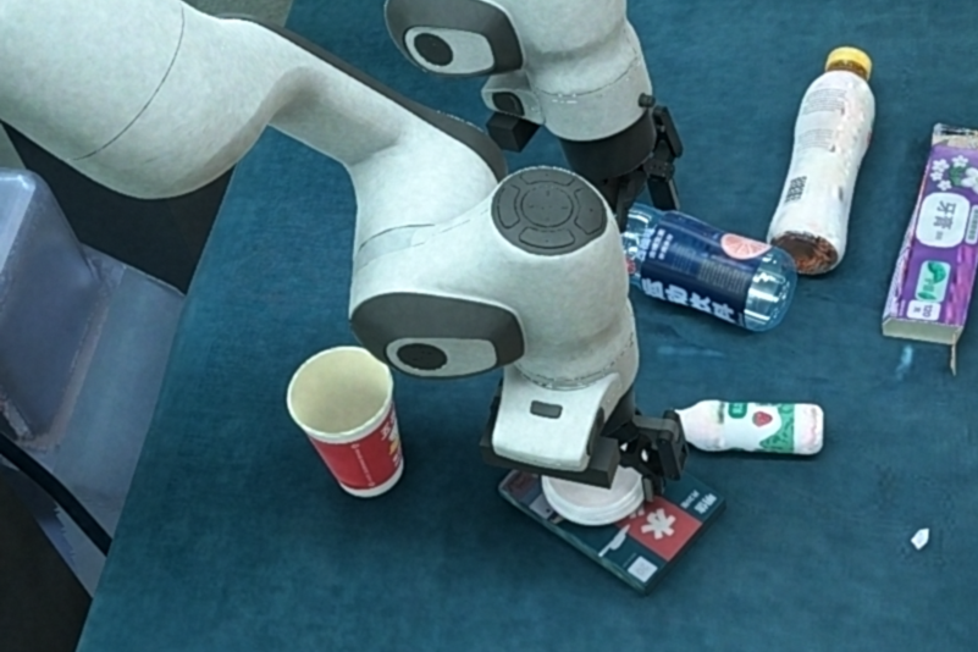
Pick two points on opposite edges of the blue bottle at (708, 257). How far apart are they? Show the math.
Physical size ≈ 6.6 cm
Opposite edges: (692, 306), (718, 229)
Size in the image = √((718 - 692)² + (306 - 229)²) = 81 px
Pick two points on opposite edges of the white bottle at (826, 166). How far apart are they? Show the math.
Physical size ≈ 5.6 cm
Opposite edges: (792, 158), (856, 174)
Size in the image = √((856 - 792)² + (174 - 158)²) = 66 px
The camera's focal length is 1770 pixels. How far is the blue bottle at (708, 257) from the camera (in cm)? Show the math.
Depth = focal length · physical size / size in the image = 1770 · 6.6 / 81 = 144.2 cm
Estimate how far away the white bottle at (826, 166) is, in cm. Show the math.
Depth = focal length · physical size / size in the image = 1770 · 5.6 / 66 = 150.2 cm
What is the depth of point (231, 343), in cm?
149.7
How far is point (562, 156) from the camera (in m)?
1.590
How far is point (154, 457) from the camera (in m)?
1.436
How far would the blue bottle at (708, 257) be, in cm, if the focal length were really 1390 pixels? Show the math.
Depth = focal length · physical size / size in the image = 1390 · 6.6 / 81 = 113.3 cm
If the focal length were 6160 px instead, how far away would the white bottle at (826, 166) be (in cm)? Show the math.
Depth = focal length · physical size / size in the image = 6160 · 5.6 / 66 = 522.7 cm
